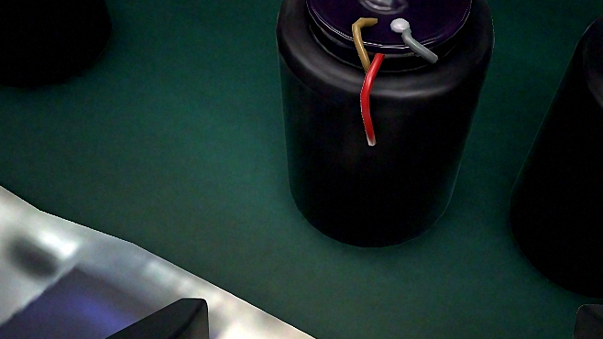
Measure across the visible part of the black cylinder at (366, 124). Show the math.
Actual span ≈ 5.9 cm
Endpoints: (283, 124), (472, 124)
Apparent span = 472 - 283 = 189 px
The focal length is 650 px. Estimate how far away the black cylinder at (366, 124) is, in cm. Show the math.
Depth = focal length · actual span / apparent span = 650 · 5.9 / 189 = 20.3 cm
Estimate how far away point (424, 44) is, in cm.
16.7
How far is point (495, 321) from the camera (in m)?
0.226
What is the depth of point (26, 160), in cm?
25.9
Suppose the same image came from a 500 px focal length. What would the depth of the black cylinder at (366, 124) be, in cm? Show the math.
Depth = focal length · actual span / apparent span = 500 · 5.9 / 189 = 15.6 cm
